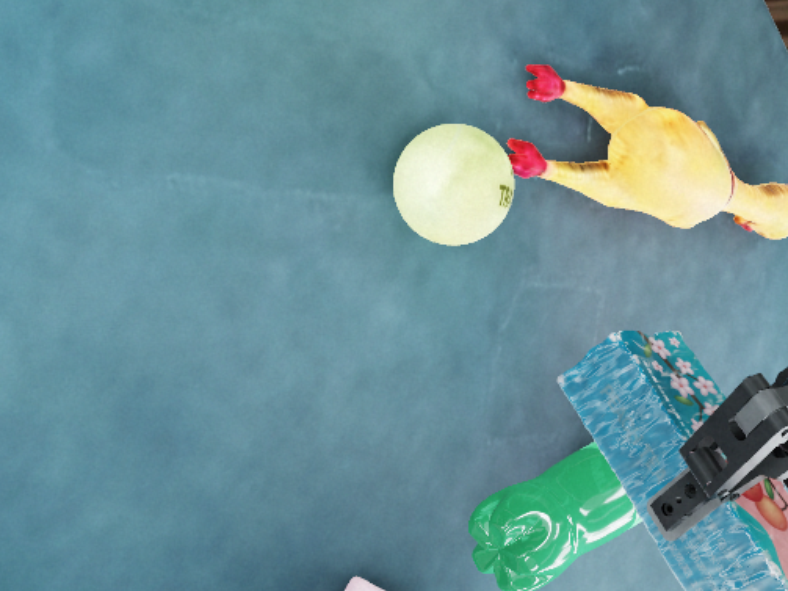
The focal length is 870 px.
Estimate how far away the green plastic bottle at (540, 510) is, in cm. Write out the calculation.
True size ≈ 5.8 cm
Edges: (523, 481), (571, 564)
Size in the image = √((571 - 523)² + (564 - 481)²) = 96 px
Distance = focal length × true size / size in the image = 870 × 5.8 / 96 = 52.6 cm
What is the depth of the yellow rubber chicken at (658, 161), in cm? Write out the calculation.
True size ≈ 7.2 cm
Edges: (642, 211), (676, 109)
Size in the image = √((676 - 642)² + (211 - 109)²) = 108 px
Distance = focal length × true size / size in the image = 870 × 7.2 / 108 = 58.0 cm
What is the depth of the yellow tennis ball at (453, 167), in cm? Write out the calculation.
True size ≈ 6.4 cm
Edges: (453, 123), (453, 244)
Size in the image = 244 - 123 = 121 px
Distance = focal length × true size / size in the image = 870 × 6.4 / 121 = 46.0 cm
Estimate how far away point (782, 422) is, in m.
0.339
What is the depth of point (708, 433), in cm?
37.0
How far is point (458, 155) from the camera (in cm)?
45.0
